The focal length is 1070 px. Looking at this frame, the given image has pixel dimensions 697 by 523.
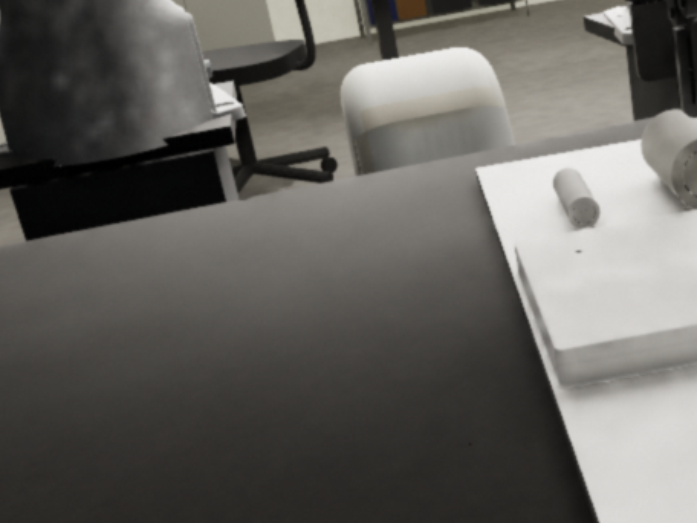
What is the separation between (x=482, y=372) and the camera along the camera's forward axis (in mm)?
365

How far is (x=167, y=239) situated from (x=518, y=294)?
0.244 meters

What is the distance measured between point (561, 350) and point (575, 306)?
32mm

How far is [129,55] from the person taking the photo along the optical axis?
2.553 ft

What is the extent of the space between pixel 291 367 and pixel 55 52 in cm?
44.7

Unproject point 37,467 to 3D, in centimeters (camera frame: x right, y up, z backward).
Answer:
(-10.0, -6.8, -37.0)

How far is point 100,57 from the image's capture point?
30.36 inches

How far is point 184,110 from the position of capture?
31.67 inches

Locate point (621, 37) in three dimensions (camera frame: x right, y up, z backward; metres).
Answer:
(0.225, 0.186, -0.861)

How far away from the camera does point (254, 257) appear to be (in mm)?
533

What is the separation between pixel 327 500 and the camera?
0.310 m

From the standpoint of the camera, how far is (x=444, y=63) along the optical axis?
33.95 inches

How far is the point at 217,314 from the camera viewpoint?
1.541 ft

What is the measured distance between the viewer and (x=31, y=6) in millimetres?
765

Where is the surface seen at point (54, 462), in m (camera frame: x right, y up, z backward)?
(-0.095, -0.066, -0.371)
